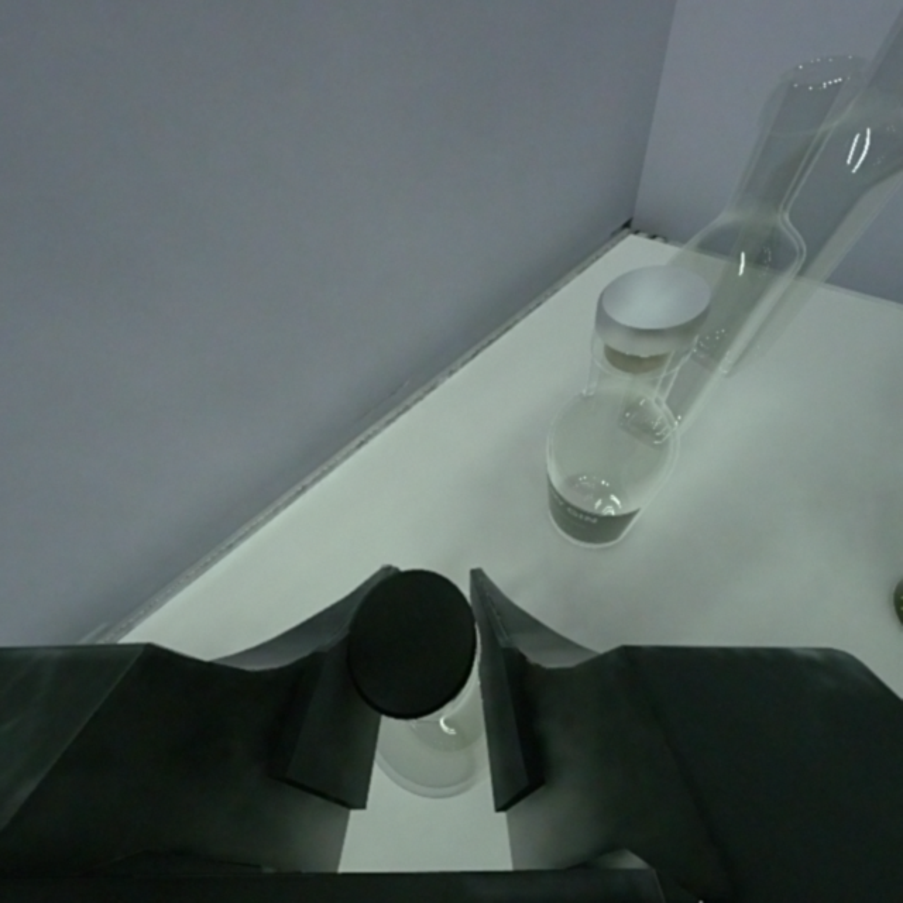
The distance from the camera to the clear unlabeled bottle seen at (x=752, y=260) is 0.17 m.
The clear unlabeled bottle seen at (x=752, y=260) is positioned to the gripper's right.
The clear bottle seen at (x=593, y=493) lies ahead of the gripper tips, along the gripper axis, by 0.06 m.
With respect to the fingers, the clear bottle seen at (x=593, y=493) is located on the right.
